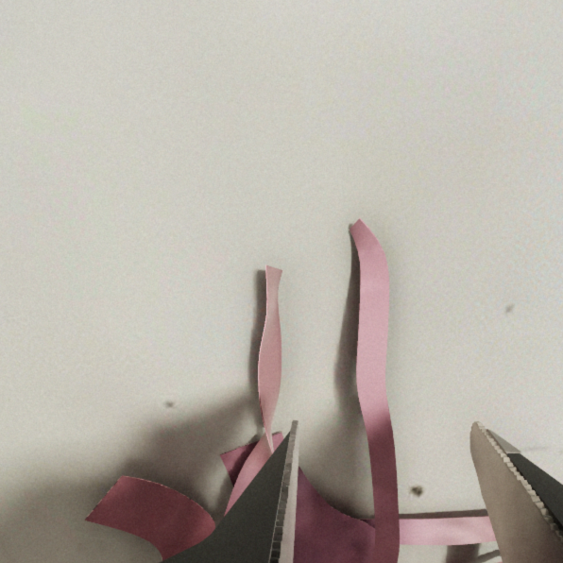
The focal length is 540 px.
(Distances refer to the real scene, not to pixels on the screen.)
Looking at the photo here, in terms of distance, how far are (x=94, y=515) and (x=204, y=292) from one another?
4.9 centimetres

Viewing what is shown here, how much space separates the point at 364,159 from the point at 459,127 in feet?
0.058

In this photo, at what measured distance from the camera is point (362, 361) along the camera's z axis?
0.098 metres

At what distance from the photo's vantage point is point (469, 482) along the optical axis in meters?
0.128

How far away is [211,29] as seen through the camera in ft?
0.291

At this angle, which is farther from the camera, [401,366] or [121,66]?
[401,366]

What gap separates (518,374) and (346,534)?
0.054 meters

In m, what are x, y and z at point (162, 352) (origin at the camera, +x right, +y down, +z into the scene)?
(-0.024, 0.015, 0.110)

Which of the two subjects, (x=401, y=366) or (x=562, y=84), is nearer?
(x=562, y=84)

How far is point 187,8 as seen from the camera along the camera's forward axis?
8.8cm

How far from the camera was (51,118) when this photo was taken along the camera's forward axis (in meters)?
0.093

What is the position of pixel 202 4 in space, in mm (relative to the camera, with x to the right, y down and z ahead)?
(-12, -42, 87)

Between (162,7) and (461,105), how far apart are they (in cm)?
5.1

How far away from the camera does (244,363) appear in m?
0.112

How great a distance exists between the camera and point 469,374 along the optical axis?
116 millimetres

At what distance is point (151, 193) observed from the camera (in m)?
0.098

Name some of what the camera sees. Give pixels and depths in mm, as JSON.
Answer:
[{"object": "pink strip", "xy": [369, 371], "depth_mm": 98}]
